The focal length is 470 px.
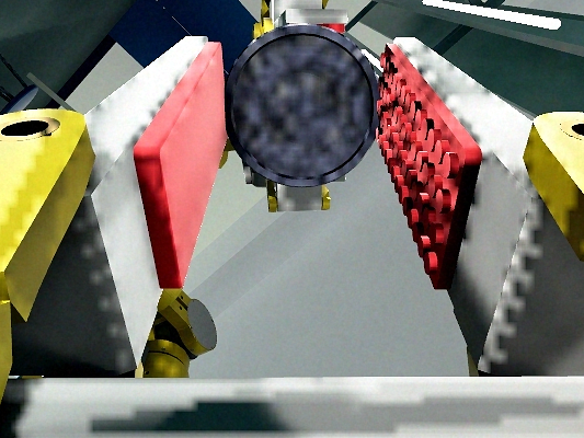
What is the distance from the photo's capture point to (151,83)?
0.07m

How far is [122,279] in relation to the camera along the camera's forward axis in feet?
0.17

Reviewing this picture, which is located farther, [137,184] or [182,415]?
[137,184]

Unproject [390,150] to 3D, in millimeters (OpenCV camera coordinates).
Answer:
(20, -14, 94)

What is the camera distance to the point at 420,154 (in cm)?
6.9

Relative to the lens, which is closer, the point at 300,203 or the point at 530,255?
the point at 530,255

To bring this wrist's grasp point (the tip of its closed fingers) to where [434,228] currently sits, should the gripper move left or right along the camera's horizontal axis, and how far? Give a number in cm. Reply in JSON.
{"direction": "right", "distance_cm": 1.7}

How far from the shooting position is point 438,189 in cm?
6.0

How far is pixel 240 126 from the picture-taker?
0.353 feet

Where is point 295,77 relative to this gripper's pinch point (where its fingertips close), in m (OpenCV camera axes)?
(-0.001, -0.004, 0.000)

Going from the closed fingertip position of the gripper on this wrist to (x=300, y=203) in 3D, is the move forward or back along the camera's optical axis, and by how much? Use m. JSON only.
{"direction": "forward", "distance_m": 0.145}

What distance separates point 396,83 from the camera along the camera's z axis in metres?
0.09

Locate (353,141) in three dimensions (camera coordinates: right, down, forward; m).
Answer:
(0.014, -0.018, 0.108)

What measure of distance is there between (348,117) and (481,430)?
8.9 centimetres

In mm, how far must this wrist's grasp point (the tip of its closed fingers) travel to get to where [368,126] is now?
17

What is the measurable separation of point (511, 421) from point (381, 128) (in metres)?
0.09

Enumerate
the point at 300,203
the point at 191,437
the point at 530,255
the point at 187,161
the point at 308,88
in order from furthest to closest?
the point at 300,203 → the point at 308,88 → the point at 187,161 → the point at 530,255 → the point at 191,437

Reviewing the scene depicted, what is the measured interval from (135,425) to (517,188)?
39mm

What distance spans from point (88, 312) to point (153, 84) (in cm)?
3.7

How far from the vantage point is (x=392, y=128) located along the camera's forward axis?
0.298 ft

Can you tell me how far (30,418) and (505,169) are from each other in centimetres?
4.5

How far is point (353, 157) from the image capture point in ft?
0.35

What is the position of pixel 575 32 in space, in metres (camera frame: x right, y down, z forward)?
(0.724, -0.477, 1.181)

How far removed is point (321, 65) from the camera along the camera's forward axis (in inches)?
4.05

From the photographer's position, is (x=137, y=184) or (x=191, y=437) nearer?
(x=191, y=437)

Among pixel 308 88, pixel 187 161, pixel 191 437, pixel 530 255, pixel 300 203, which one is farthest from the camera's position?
pixel 300 203
